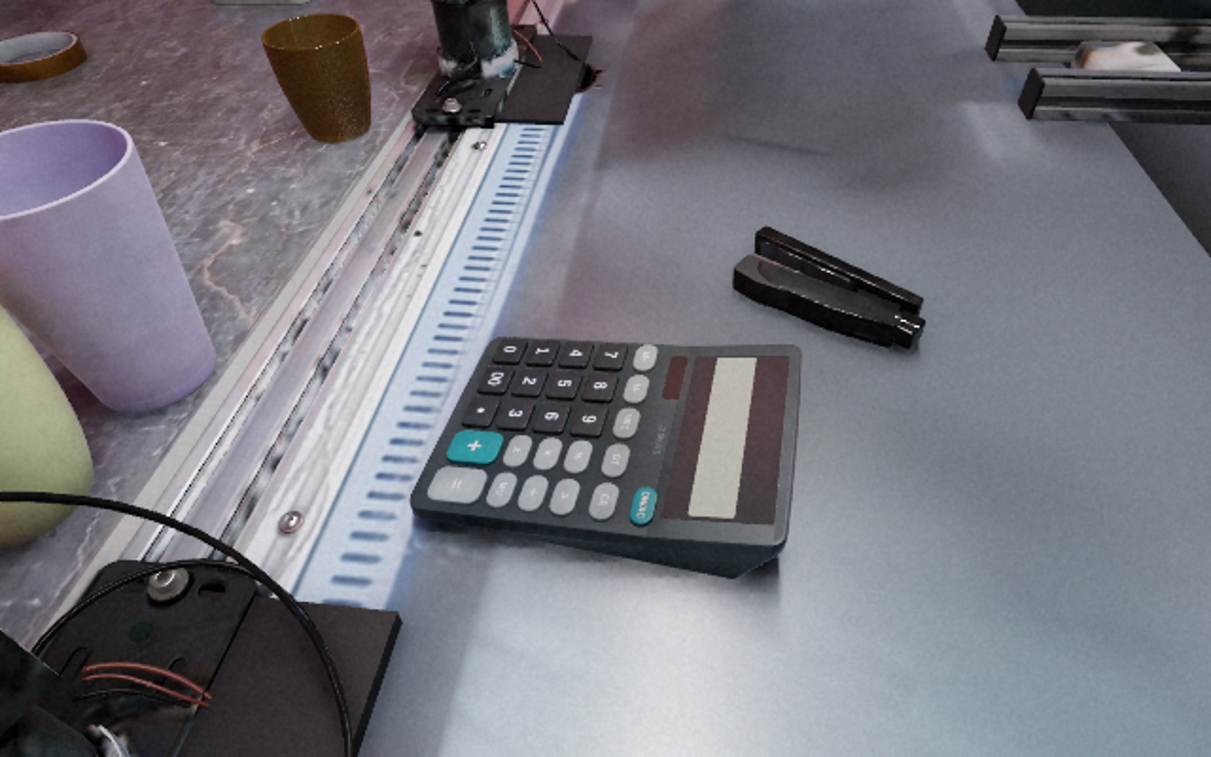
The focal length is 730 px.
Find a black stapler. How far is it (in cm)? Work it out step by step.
Position in the image: (757, 275)
Opposite edges: (745, 256), (920, 336)
Apparent span = sqrt((920 - 745)^2 + (336 - 256)^2) = 192 px
Real span ≈ 10.8 cm
Depth = focal length * real span / apparent span = 730 * 10.8 / 192 = 41.1 cm
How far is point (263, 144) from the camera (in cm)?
59.4
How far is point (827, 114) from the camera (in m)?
0.595
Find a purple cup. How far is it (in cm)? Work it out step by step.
Position in the image: (59, 178)
Opposite edges: (30, 125), (140, 412)
Apparent span = sqrt((140 - 30)^2 + (412 - 125)^2) = 307 px
Real span ≈ 14.4 cm
Depth = focal length * real span / apparent span = 730 * 14.4 / 307 = 34.2 cm
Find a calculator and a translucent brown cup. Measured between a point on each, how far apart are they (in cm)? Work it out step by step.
Calculator: pixel (702, 466), depth ≈ 30.9 cm
Translucent brown cup: pixel (332, 89), depth ≈ 55.2 cm
Difference in the image plane ≈ 35.8 cm
Depth difference = 55.2 - 30.9 = 24.3 cm
Total distance = sqrt(difference in the image plane^2 + depth difference^2) = sqrt(35.8^2 + 24.3^2) = 43.3 cm
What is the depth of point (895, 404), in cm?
37.2
